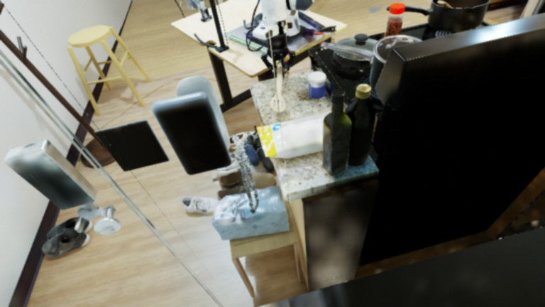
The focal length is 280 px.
(1) Is the saucepan at 378,63 less than 4 ft out from the lens?
Solution: yes
(2) Is the dark grey sneaker at 54,248 less than 8 ft out from the lens?
Solution: yes
(3) Is the light blue box at 237,224 less than 2 ft out from the lens?
Solution: no
(4) Is the dark bottle at 335,133 less than 3.3 ft out from the lens?
Solution: yes
(5) Is the white sneaker at 199,205 less than 3.1 ft out from the lens?
Solution: no
(6) Is the surface at 76,286 less than 2.4 ft out from the lens?
Solution: no
(7) Is the surface at 190,208 nearer to the camera than the surface at 506,175, or the other way round?
Solution: the surface at 506,175
(8) From the camera, how far is the surface at 164,266?
Solution: 5.2 ft
